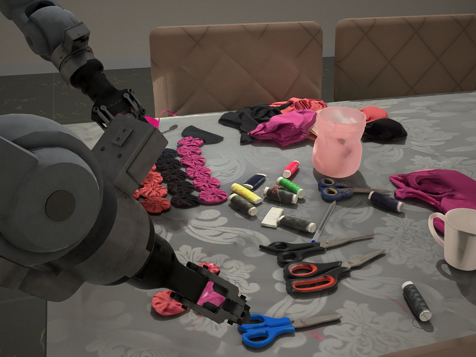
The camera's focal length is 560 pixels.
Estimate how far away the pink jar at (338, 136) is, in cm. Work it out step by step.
Physical span ~ 14.0 cm
Opposite edges: (333, 177), (343, 106)
Span in the image = sqrt((343 - 333)**2 + (177 - 106)**2) = 72 px
Distance from the camera = focal length * physical span / span in the image = 560 * 14.0 / 72 = 108.9 cm
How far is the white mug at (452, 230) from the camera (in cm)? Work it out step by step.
Physical span ~ 8.2 cm
Opposite edges: (452, 209), (452, 266)
Span in the image = 266 - 209 = 57 px
Distance from the camera = focal length * physical span / span in the image = 560 * 8.2 / 57 = 80.6 cm
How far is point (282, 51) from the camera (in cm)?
139.6
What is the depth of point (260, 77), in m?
1.400
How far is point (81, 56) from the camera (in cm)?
102.7
